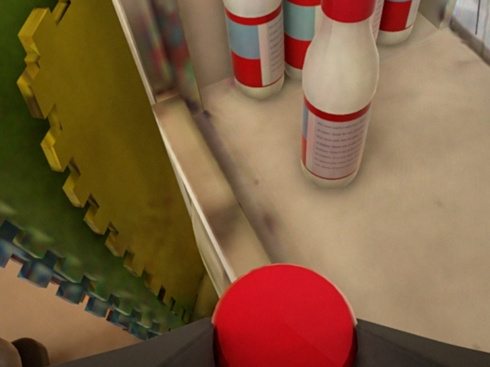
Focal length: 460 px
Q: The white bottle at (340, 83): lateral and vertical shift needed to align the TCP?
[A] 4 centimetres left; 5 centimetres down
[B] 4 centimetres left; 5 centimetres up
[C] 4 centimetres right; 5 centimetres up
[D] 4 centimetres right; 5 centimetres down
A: C
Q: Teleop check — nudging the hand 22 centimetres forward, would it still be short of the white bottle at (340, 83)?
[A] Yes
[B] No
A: B
